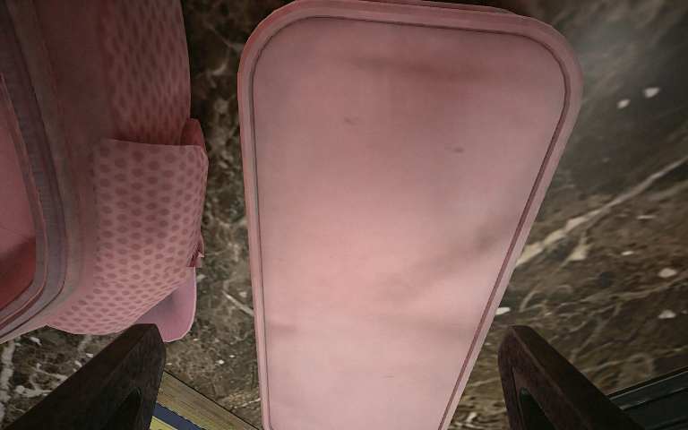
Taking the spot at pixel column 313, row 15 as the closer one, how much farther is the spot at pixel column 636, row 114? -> 1.4 in.
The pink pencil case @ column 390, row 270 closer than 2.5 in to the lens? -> No.
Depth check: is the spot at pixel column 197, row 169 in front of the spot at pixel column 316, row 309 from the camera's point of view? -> Yes.
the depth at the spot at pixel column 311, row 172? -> 4.3 in.
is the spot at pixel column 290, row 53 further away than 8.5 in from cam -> No.
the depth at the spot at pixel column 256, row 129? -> 4.1 in.
